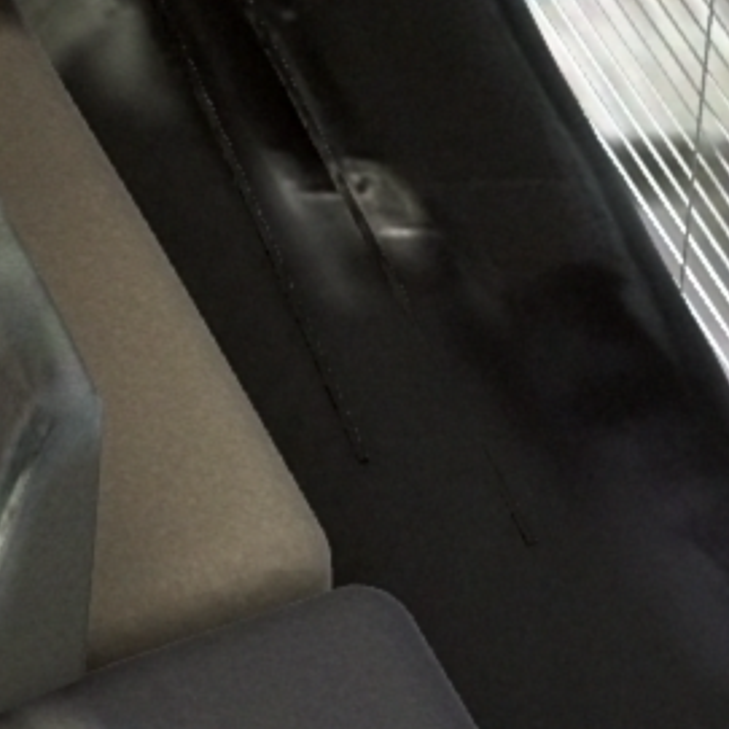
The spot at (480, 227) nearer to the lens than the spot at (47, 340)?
No
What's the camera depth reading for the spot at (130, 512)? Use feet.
8.5 ft
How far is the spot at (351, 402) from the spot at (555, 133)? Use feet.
0.7 ft
